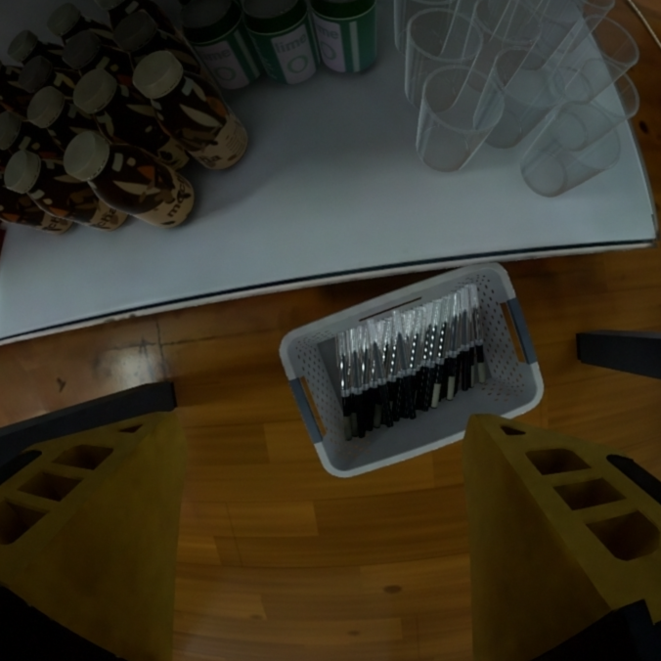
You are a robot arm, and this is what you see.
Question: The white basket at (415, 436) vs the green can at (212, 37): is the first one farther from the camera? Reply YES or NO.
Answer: YES

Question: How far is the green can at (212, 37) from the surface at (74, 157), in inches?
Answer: About 6.4 inches

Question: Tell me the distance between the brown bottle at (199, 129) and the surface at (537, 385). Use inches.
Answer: About 15.8 inches

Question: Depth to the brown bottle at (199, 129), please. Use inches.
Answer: About 11.0 inches

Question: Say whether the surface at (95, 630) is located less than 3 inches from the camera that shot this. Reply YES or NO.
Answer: YES

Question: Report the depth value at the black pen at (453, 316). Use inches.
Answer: About 17.7 inches

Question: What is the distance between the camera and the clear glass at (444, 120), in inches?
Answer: About 13.2 inches

